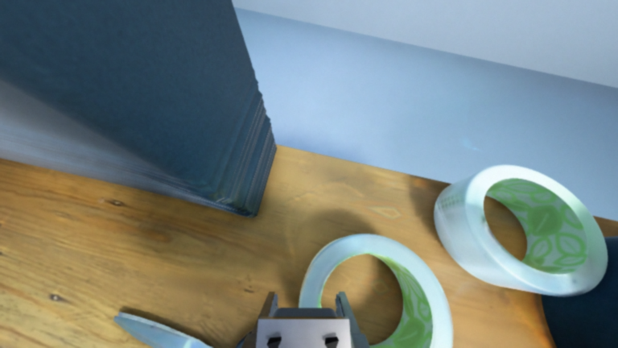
> How far does the clear tape roll located at <432, 328> lie from the point of view of this shot? Say it as you would aloud.
one hundred twenty-four millimetres
> From the clear tape roll located at <432, 328>, how far is the white roll located at <576, 249>? Say it as you would aloud.
one hundred forty-three millimetres
> Tell me the distance between the camera and the white roll located at <576, 249>. Say it as you would aloud.
one hundred forty-nine millimetres
